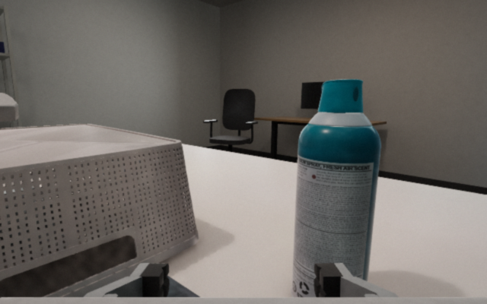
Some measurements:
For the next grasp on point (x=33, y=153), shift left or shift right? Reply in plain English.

Relative to my fingers, point (x=33, y=153) is on my left.

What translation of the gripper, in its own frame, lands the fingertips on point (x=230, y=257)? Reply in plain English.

In the tool frame, the offset from the fingertips to point (x=230, y=257) is 0.5 inches to the left, 2.6 inches down and 6.6 inches forward.

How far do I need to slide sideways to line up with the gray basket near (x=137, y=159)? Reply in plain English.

The left-right offset of the gray basket near (x=137, y=159) with respect to the end effector is 4.2 inches to the left.

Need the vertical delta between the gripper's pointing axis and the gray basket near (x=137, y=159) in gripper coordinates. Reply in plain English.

Looking through the wrist camera, the vertical separation between the gripper's forward line and the gray basket near (x=137, y=159) is 2.0 inches up.

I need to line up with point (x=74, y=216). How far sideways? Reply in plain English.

The TCP must translate sideways to align with point (x=74, y=216), by 5.7 inches to the left.

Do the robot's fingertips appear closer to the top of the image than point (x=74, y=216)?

No.

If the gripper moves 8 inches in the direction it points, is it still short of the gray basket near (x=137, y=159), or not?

no

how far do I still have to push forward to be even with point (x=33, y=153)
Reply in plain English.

Measured along the approach axis, the fingertips are short of point (x=33, y=153) by 4.5 inches.

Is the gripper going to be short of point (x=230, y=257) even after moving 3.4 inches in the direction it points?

yes

